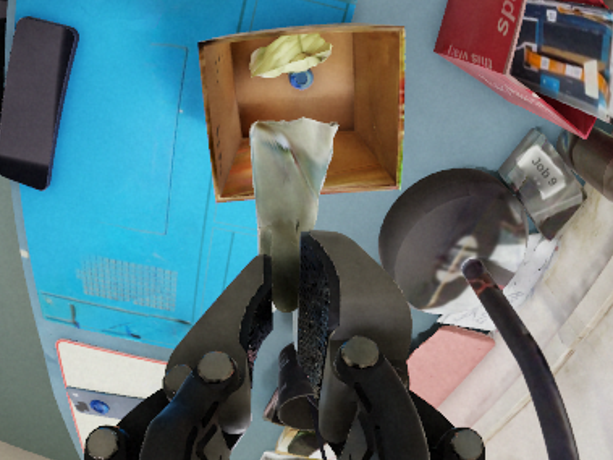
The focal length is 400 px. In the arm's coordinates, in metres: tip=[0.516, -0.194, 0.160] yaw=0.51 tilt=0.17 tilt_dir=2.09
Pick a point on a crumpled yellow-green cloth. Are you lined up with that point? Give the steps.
Crumpled yellow-green cloth: pixel (311, 52)
Where the gripper would land: (283, 101)
Error right in the picture ≈ 0.021 m
Error up in the picture ≈ 0.046 m
Picture right, in the arm's axes = (cos(yaw), sin(yaw)) = (cos(0.51), sin(0.51)) = (0.873, 0.488)
Picture up, in the arm's axes = (-sin(yaw), cos(yaw)) = (-0.488, 0.873)
Move = error right * picture right + error up * picture up = 0.021 * (0.873, 0.488) + 0.046 * (-0.488, 0.873) = (-0.004, 0.050) m
New position = tip + move = (0.516, -0.194) + (-0.004, 0.050) = (0.512, -0.144) m
Distance to move = sqrt((-0.004)^2 + 0.050^2) = 0.050 m
Lined up (within 0.02 m)? 0.050 >= 0.02, so no
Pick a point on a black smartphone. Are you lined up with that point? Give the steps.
Black smartphone: pixel (36, 97)
Where the gripper would land: (283, 101)
Error right in the picture ≈ -0.233 m
Error up in the picture ≈ 0.027 m
Picture right, in the arm's axes = (cos(yaw), sin(yaw)) = (cos(0.51), sin(0.51)) = (0.873, 0.488)
Picture up, in the arm's axes = (-sin(yaw), cos(yaw)) = (-0.488, 0.873)
Move = error right * picture right + error up * picture up = -0.233 * (0.873, 0.488) + 0.027 * (-0.488, 0.873) = (-0.217, -0.090) m
New position = tip + move = (0.516, -0.194) + (-0.217, -0.090) = (0.299, -0.284) m
Distance to move = sqrt((-0.217)^2 + (-0.090)^2) = 0.235 m
Lined up (within 0.02 m)? 0.235 >= 0.02, so no
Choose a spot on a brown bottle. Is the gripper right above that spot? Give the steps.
Brown bottle: pixel (608, 164)
Where the gripper would land: (283, 101)
Error right in the picture ≈ 0.291 m
Error up in the picture ≈ -0.008 m
Picture right, in the arm's axes = (cos(yaw), sin(yaw)) = (cos(0.51), sin(0.51)) = (0.873, 0.488)
Picture up, in the arm's axes = (-sin(yaw), cos(yaw)) = (-0.488, 0.873)
Move = error right * picture right + error up * picture up = 0.291 * (0.873, 0.488) + (-0.008) * (-0.488, 0.873) = (0.258, 0.135) m
New position = tip + move = (0.516, -0.194) + (0.258, 0.135) = (0.774, -0.059) m
Distance to move = sqrt(0.258^2 + 0.135^2) = 0.291 m
Lined up (within 0.02 m)? 0.291 >= 0.02, so no
